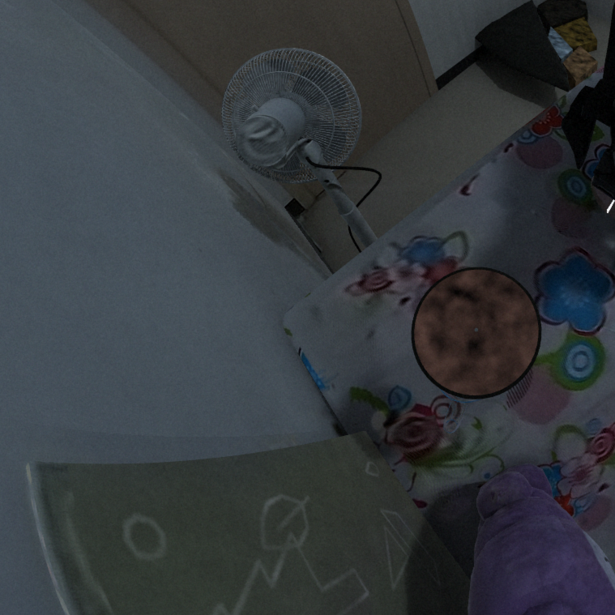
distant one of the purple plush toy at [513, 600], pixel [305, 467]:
pixel [305, 467]
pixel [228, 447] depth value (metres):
0.18
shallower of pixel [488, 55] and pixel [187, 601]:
pixel [187, 601]
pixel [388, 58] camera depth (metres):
1.04
